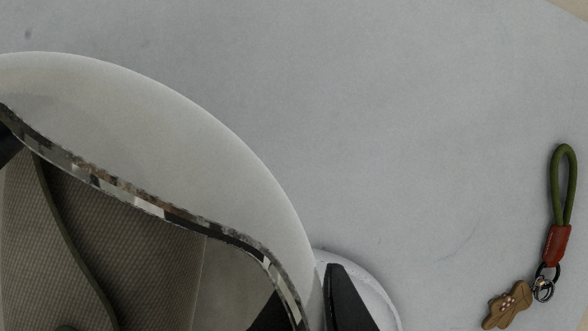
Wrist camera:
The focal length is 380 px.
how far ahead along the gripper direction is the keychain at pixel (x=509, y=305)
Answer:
11.2 cm
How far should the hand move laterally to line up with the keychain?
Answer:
16.0 cm right
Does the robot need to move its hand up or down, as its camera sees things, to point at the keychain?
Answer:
down
